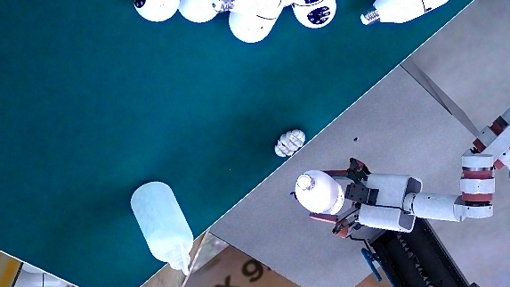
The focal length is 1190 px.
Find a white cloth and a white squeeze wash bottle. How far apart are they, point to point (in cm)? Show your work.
White cloth: at (294, 138), depth ~ 203.3 cm
White squeeze wash bottle: at (167, 217), depth ~ 193.0 cm
Gap in the image plane ~ 24.3 cm
Depth gap = 203.3 - 193.0 = 10.3 cm
Straight-line distance = sqrt(gap in the image plane**2 + depth gap**2) = sqrt(24.3**2 + 10.3**2) = 26.4 cm
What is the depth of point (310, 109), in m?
2.024
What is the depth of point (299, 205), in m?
2.678
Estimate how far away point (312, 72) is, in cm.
196.5
